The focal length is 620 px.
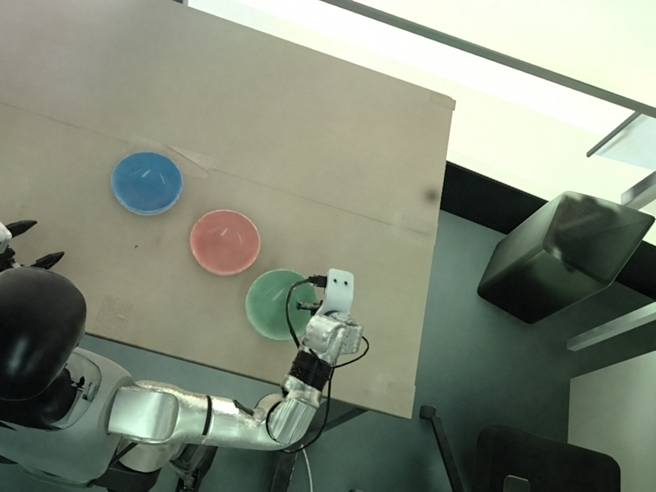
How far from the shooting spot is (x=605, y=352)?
7.487 feet

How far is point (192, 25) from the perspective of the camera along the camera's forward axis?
4.724 feet

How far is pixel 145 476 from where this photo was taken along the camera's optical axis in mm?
1138

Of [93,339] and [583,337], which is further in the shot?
[583,337]

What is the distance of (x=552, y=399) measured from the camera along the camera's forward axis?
2.153m

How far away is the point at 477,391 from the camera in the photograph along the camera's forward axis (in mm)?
2096

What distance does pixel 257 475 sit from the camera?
71.57 inches

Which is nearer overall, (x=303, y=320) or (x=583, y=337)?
(x=303, y=320)

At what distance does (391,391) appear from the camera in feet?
3.980

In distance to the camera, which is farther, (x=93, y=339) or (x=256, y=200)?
(x=93, y=339)

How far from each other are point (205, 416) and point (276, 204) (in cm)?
57.9

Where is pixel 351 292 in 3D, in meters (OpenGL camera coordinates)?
(0.040, -0.079, -1.053)

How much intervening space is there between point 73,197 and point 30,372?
657 mm

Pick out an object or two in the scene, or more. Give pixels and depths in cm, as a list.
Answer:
- pink bowl (227, 251): 123.8 cm
- blue bowl (138, 190): 124.2 cm

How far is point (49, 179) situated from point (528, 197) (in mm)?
1545

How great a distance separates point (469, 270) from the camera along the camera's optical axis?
227.6 centimetres

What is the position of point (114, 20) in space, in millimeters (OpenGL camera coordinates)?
(-479, 508, -1393)

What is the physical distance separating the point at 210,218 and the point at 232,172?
146 mm
